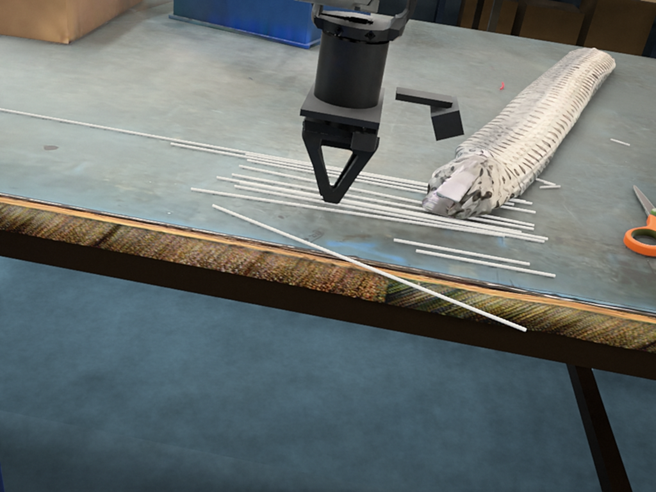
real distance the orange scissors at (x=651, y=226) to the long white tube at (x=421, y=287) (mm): 305
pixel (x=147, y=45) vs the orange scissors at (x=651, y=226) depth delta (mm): 407
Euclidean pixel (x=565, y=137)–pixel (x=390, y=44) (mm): 517
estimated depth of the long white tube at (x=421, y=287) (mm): 530
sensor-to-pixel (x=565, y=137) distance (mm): 940
